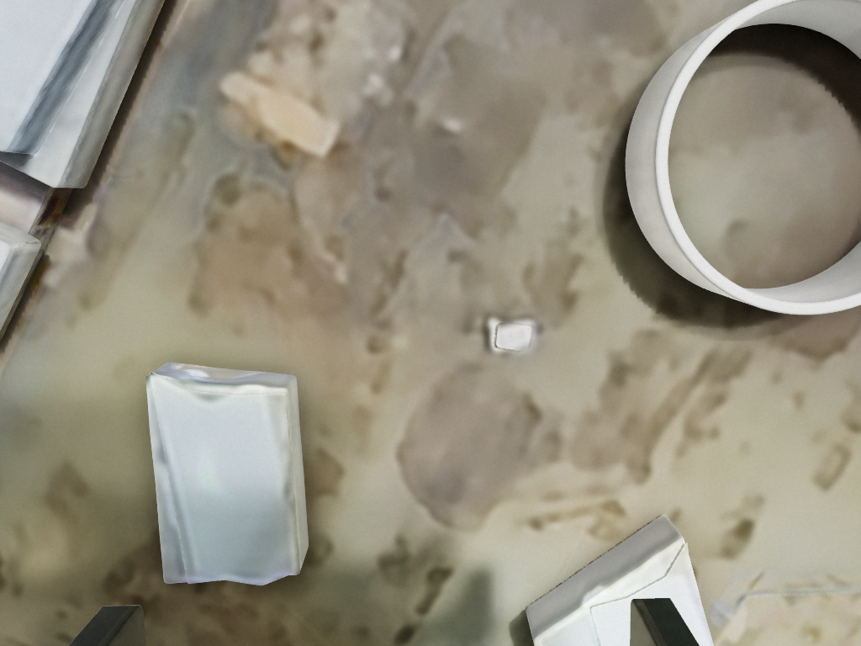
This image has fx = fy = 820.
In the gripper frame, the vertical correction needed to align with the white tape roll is 9.4 cm up.
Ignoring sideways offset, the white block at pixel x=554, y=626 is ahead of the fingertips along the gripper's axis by 7.5 cm.
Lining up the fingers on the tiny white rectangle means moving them 3.2 cm to the right and 4.2 cm up.
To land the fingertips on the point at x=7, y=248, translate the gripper 9.9 cm to the left, 6.8 cm up and 5.5 cm forward.
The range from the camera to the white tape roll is 21.5 cm.
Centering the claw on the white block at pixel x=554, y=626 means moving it 4.3 cm to the right and 4.2 cm down.
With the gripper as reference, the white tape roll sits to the right.
